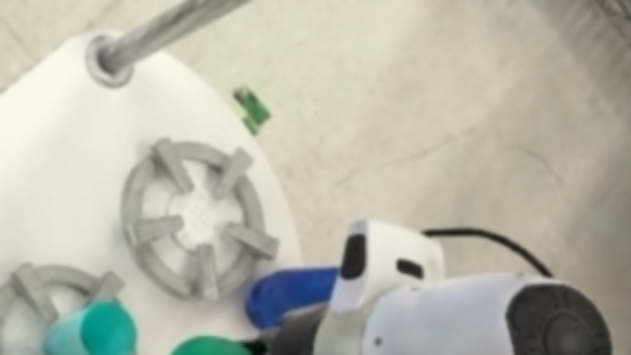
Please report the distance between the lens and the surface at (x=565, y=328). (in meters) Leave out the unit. 1.12
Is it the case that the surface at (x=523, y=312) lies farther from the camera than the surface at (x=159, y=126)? No
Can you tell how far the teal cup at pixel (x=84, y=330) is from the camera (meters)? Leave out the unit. 1.51
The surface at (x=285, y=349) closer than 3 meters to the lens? Yes
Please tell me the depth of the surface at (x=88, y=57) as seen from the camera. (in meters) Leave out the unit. 1.60
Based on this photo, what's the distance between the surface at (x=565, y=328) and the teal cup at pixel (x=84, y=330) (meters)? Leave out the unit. 0.50
